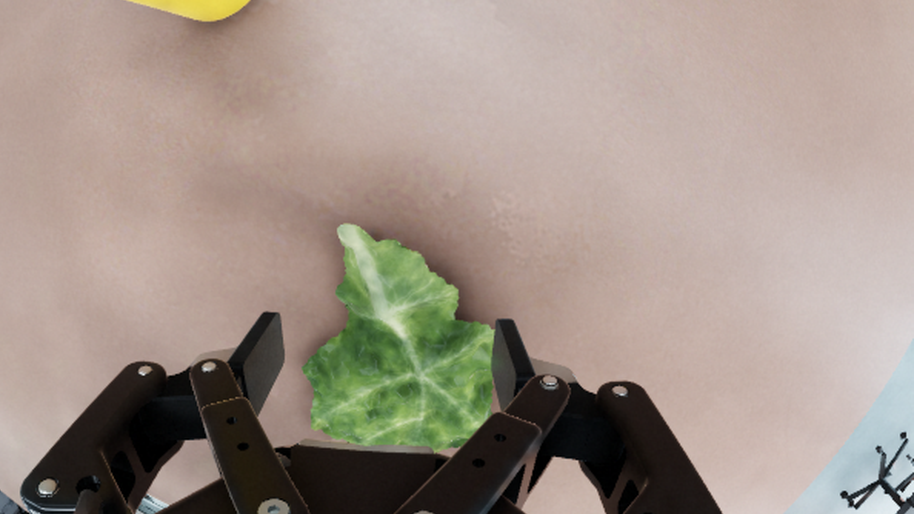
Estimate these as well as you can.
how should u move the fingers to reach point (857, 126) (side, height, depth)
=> Right: 13.4 inches, up: 3.8 inches and forward: 3.0 inches.
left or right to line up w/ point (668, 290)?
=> Right.
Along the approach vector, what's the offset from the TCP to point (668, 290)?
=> ~3.1 inches.
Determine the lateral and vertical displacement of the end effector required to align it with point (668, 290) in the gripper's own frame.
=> Right: 6.5 inches and down: 0.9 inches.
